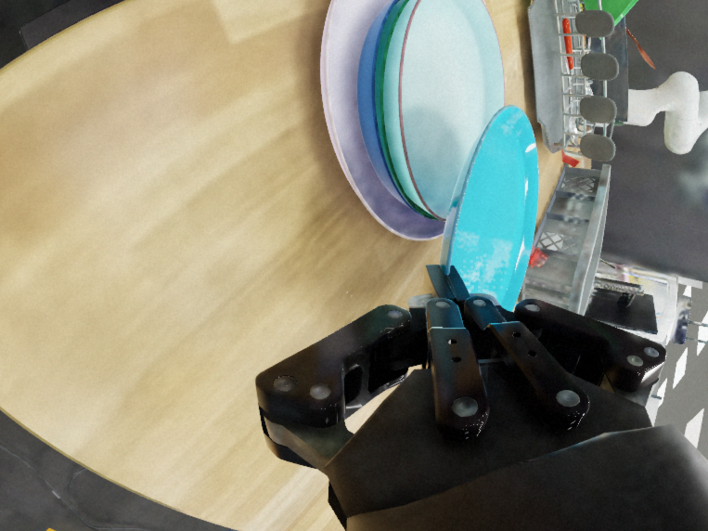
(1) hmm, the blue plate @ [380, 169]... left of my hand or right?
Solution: left
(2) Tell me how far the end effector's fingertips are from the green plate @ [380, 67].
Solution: 11.9 cm
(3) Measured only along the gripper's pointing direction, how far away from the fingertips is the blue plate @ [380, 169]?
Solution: 6.6 cm
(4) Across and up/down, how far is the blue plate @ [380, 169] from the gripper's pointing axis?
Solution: left 2.6 cm, up 4.7 cm
